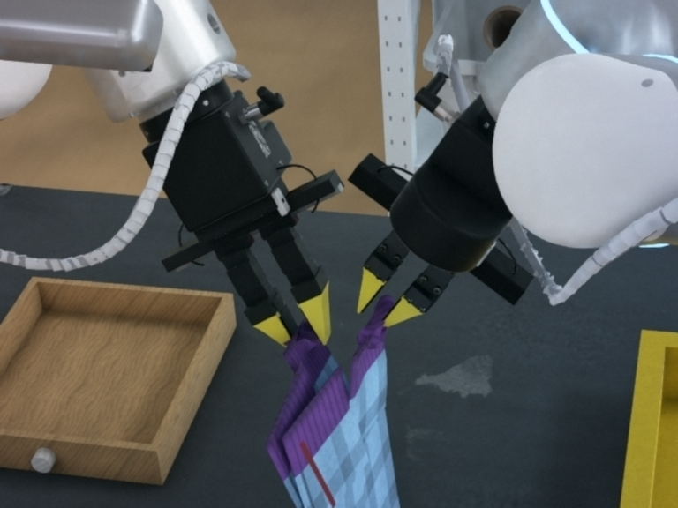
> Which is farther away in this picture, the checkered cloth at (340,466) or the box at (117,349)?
the box
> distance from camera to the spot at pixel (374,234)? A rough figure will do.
169 cm
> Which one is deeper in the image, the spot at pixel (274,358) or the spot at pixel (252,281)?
the spot at pixel (274,358)
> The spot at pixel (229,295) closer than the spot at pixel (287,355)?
no
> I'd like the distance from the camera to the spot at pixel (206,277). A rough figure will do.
164 cm
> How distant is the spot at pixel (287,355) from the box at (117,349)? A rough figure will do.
50 cm
